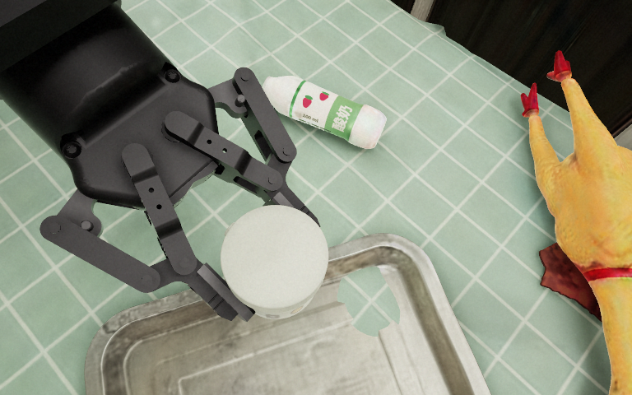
- Depth of the point at (204, 384) from the viewer?
- 305 millimeters
- What depth does the camera see the point at (25, 12) at?
- 154 millimeters
- In this picture, how far from the camera is the point at (623, 22)?
- 534 millimeters
- Who's closer to the camera, the point at (521, 35) or the point at (123, 380)?
- The point at (123, 380)
- Which object, the point at (276, 231) or the point at (454, 13), has more distance to the camera?
- The point at (454, 13)
